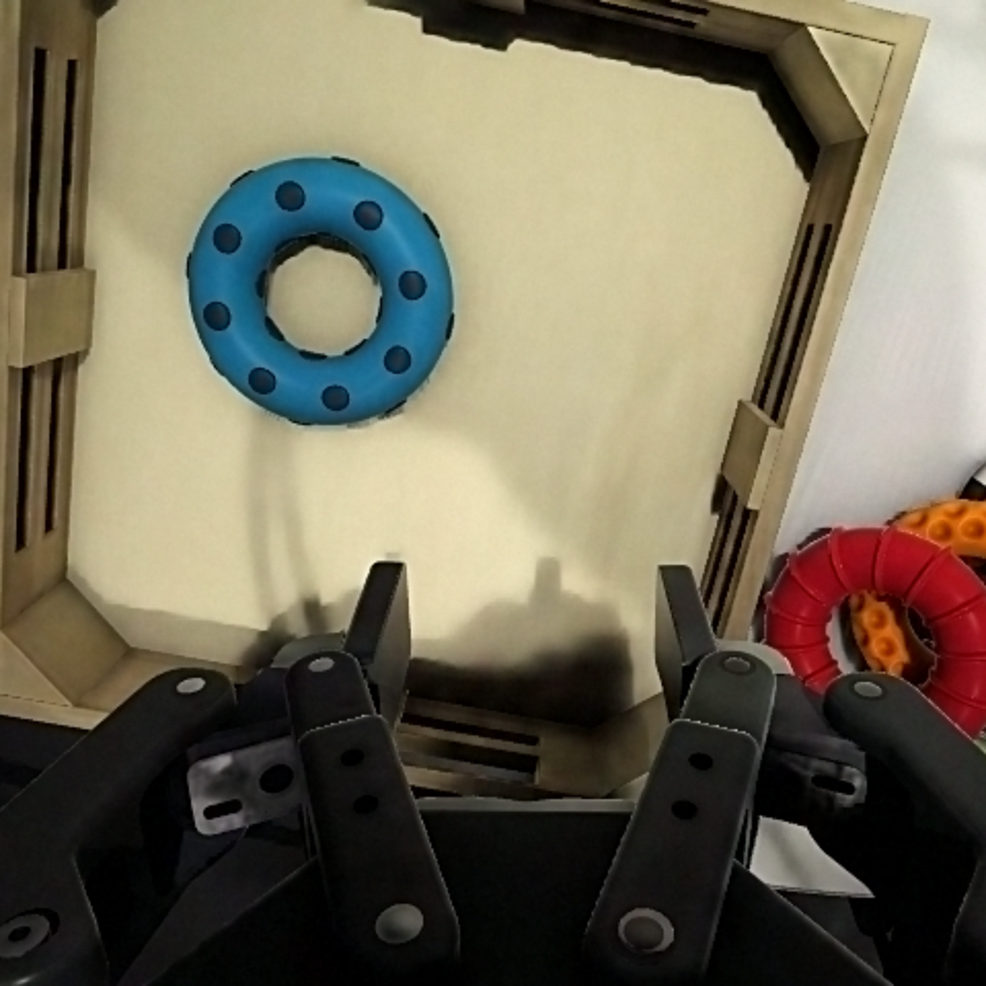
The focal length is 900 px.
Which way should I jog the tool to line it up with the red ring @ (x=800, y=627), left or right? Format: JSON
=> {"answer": "right"}
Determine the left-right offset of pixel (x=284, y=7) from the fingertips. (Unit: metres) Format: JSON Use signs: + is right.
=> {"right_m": -0.088}
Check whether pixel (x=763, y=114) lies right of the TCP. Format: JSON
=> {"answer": true}
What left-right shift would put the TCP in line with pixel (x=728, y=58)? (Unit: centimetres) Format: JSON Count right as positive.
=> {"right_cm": 7.0}
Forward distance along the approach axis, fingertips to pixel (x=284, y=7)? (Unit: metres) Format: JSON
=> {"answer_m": 0.191}
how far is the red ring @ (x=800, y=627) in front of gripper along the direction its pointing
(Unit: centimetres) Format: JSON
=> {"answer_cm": 15.0}
